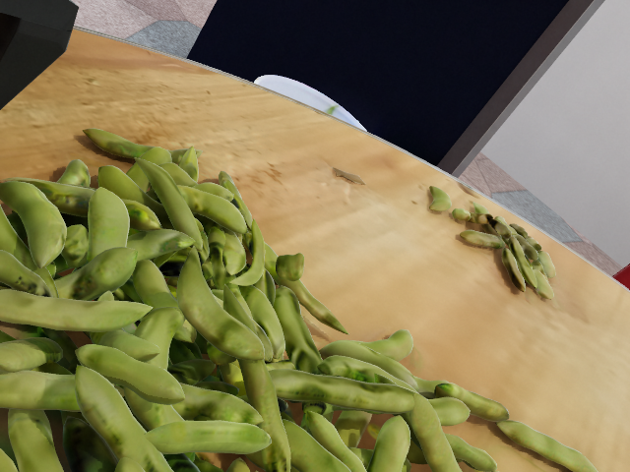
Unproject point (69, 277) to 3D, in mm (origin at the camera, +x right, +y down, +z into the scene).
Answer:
(-88, 15, 257)

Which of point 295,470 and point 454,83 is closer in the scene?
point 295,470

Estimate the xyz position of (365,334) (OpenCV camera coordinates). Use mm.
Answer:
(26, 51, 370)

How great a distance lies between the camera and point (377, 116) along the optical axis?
198.2 cm

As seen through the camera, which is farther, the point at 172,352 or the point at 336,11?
the point at 336,11

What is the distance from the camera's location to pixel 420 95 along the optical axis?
1.913m

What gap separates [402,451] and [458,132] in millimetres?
1691

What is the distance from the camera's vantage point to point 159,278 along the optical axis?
27.4 centimetres

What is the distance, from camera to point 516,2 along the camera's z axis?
1.747 meters

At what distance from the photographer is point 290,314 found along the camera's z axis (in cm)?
32.0

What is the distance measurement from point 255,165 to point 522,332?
205 mm

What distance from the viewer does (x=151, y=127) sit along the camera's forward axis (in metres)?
0.407

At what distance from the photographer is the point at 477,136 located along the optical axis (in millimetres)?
1876

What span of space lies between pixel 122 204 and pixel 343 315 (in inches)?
5.66

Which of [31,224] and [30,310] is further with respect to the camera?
[31,224]

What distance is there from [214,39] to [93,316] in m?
2.015

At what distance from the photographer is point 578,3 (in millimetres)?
1688
